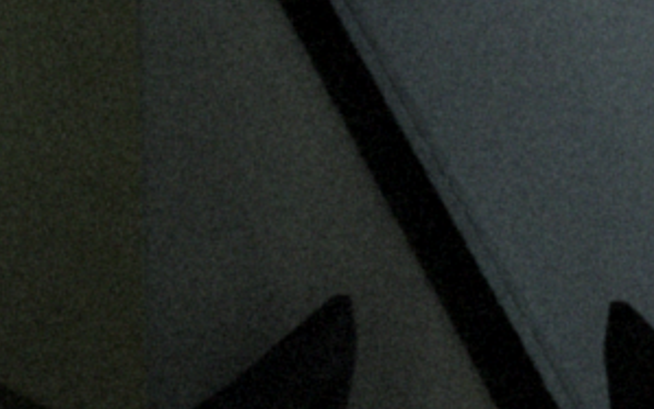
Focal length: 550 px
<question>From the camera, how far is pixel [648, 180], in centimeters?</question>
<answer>Depth: 15.0 centimeters.</answer>
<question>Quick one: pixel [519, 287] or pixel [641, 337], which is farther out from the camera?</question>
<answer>Pixel [519, 287] is further.</answer>
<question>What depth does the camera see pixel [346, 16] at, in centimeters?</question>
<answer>13.8 centimeters or so.</answer>
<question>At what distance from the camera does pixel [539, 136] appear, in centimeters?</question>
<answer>14.3 centimeters, roughly.</answer>
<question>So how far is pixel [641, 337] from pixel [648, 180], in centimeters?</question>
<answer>Around 8.9 centimeters, point to point.</answer>
